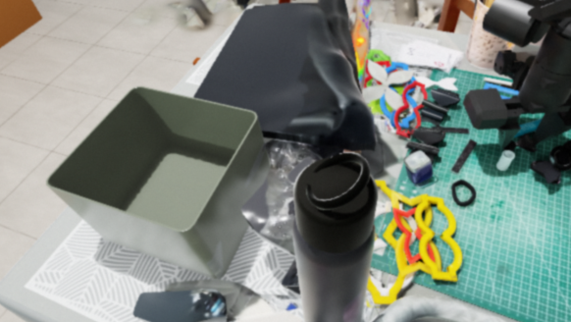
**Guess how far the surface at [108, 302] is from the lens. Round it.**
21 inches

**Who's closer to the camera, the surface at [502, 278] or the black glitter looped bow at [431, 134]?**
the surface at [502, 278]

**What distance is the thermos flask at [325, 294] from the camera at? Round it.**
13 inches

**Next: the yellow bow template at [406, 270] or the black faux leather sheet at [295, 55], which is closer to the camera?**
the yellow bow template

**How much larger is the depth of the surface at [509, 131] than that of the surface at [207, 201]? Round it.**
4 inches

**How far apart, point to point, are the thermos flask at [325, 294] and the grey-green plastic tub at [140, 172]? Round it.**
17 inches

